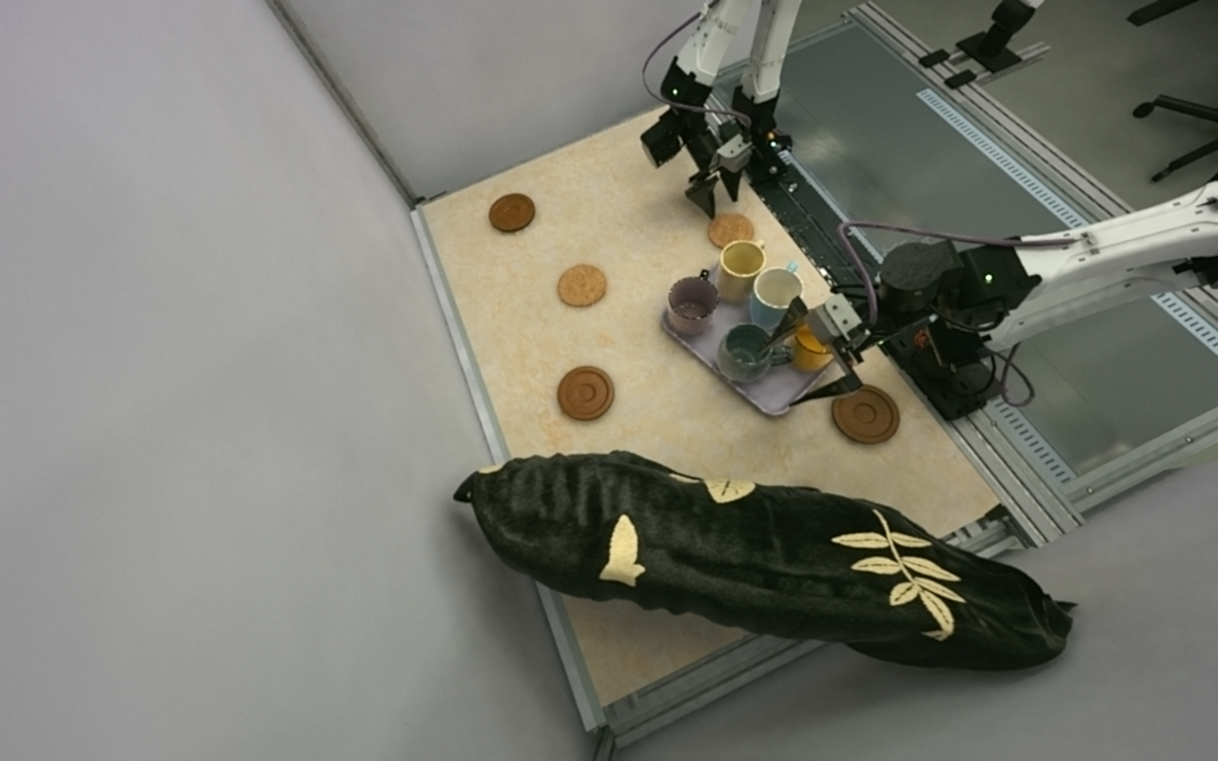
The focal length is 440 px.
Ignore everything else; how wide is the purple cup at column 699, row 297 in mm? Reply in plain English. 92 millimetres, roughly.
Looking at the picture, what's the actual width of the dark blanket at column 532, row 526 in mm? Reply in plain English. About 184 millimetres.
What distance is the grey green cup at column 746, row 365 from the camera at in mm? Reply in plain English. Approximately 744 millimetres.
